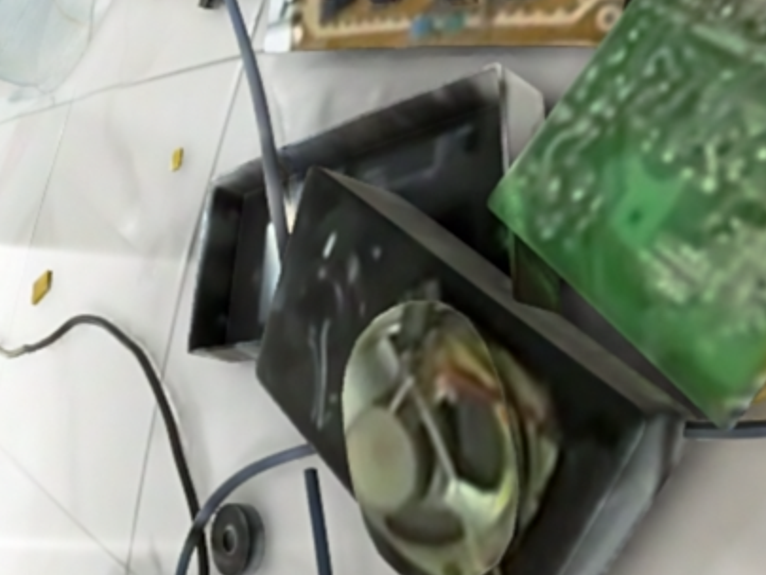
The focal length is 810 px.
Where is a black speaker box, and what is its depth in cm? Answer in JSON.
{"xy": [454, 445], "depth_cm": 22.5}
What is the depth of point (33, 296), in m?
0.629
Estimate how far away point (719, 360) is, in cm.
21.0
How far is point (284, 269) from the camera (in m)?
0.327
